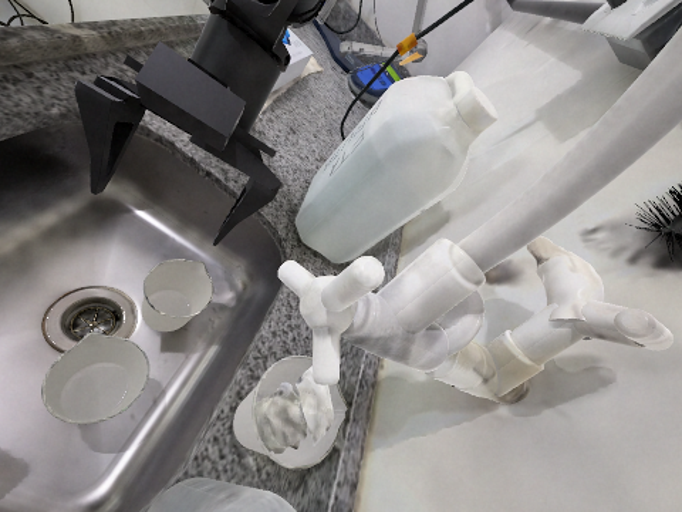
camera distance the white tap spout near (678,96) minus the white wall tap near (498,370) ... -0.08 metres
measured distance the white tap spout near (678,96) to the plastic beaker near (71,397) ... 0.51 metres
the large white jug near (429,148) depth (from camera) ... 0.30 metres
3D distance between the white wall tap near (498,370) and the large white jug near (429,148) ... 0.23 metres
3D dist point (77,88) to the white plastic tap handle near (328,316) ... 0.21 metres
